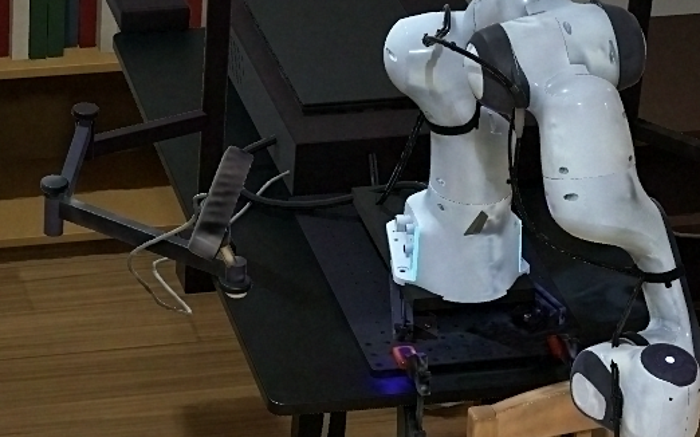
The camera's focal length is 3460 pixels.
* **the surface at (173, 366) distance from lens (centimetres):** 605
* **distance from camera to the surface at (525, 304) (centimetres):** 462
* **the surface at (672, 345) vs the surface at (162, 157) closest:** surface at (672, 345)
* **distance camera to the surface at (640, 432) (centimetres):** 404
